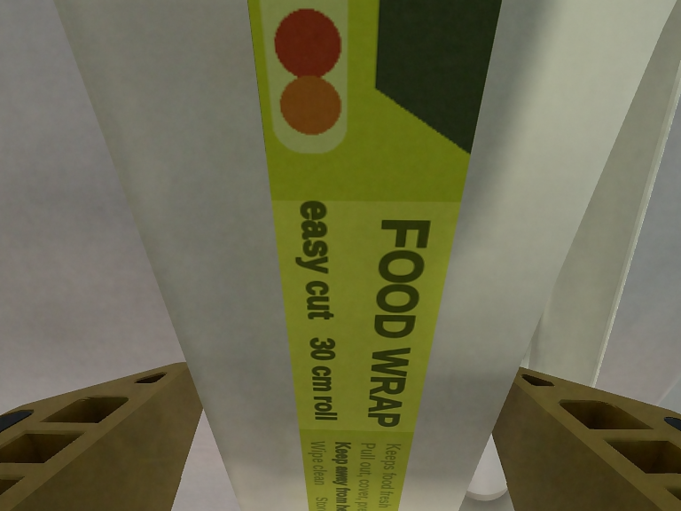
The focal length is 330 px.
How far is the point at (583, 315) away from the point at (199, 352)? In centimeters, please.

13.8 cm

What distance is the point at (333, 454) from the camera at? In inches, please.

3.4 in

